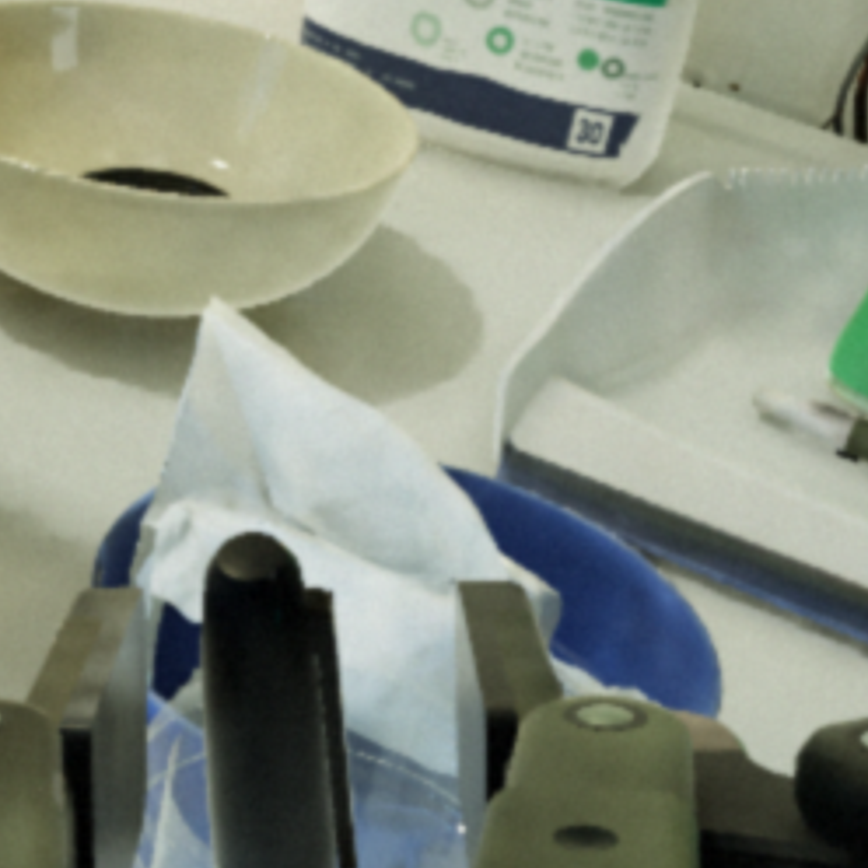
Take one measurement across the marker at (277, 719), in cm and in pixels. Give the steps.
Physical span ≈ 1.3 cm
Edges: (203, 726), (342, 714)
Span in pixels = √((342 - 203)² + (726 - 714)²) = 140 px
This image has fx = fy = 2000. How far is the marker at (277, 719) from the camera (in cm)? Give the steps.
Depth = focal length × physical span / span in pixels = 2000 × 1.3 / 140 = 18.6 cm
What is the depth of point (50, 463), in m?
0.454
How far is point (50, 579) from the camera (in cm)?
41.3
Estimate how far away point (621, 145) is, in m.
0.670
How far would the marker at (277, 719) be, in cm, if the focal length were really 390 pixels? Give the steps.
Depth = focal length × physical span / span in pixels = 390 × 1.3 / 140 = 3.6 cm
